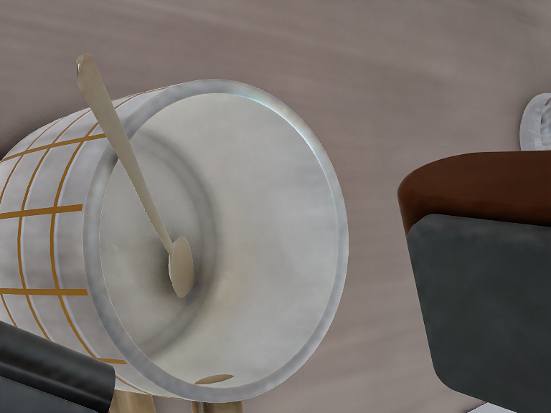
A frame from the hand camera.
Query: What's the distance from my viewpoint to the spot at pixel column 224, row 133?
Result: 0.199m
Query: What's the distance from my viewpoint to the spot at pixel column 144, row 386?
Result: 0.148m
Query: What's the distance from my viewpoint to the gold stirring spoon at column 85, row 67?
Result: 0.103m
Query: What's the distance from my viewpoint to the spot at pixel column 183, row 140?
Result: 0.217m
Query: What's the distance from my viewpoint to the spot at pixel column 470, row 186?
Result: 0.069m
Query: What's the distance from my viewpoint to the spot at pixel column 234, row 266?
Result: 0.226m
